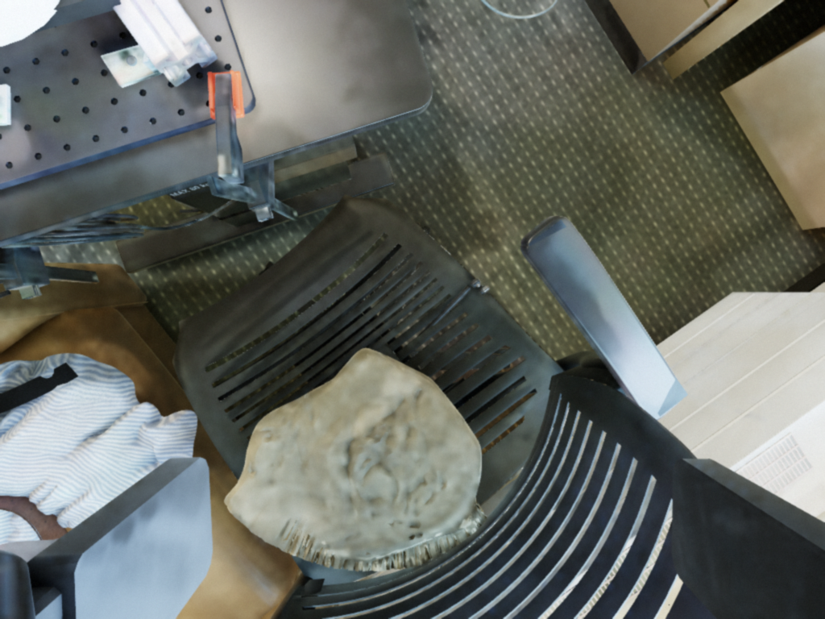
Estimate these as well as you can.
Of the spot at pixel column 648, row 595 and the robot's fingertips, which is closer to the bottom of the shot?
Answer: the spot at pixel column 648, row 595
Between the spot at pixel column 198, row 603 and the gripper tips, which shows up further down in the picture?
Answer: the spot at pixel column 198, row 603
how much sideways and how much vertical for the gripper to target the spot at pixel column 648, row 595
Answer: right 181 millimeters, down 198 millimeters
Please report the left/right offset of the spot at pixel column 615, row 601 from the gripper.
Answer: right 162 millimeters
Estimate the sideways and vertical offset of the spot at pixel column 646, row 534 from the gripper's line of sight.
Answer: right 189 millimeters, down 161 millimeters
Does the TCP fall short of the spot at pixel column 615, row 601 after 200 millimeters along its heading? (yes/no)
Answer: yes
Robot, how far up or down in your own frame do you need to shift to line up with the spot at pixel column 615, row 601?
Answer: down 216 millimeters
